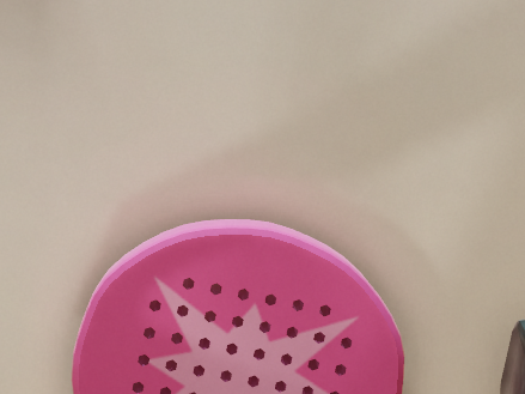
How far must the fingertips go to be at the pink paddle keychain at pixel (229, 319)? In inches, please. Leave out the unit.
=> 0.5
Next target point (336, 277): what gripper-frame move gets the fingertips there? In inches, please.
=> 0.6 to the right, then 0.0 up, then 0.6 forward
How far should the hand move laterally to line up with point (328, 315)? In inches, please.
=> 0.6 to the right
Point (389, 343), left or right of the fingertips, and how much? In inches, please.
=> 0.9 to the right
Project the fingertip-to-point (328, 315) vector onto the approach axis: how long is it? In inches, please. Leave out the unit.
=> 0.5
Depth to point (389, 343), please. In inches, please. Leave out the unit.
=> 4.4
